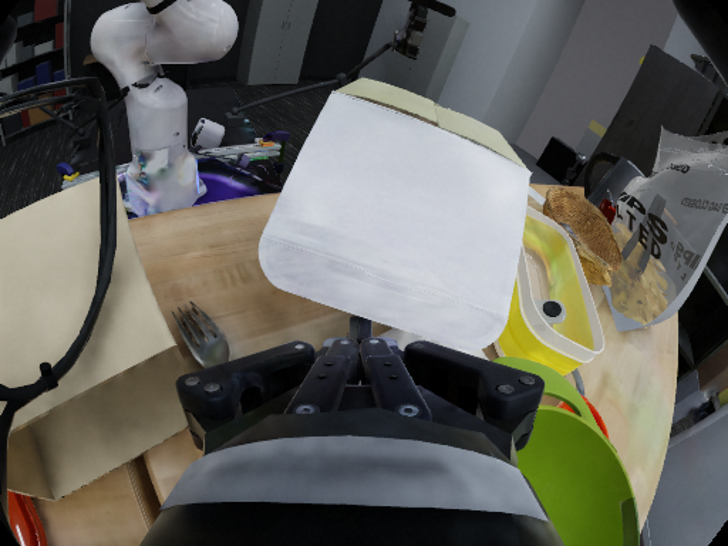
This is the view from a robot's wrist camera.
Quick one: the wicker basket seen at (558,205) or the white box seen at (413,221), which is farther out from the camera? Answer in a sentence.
I think the wicker basket.
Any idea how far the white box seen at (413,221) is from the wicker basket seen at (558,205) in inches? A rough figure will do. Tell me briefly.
~19 inches
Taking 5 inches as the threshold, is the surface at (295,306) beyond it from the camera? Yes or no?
yes
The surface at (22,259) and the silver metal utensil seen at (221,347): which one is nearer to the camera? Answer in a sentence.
The nearer one is the surface at (22,259).
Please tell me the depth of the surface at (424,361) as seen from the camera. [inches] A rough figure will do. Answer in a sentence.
The surface at (424,361) sits about 4 inches away.
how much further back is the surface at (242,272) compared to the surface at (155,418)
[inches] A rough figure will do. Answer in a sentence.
I'd say 4 inches.
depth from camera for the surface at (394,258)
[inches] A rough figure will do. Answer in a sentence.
The depth is 7 inches.
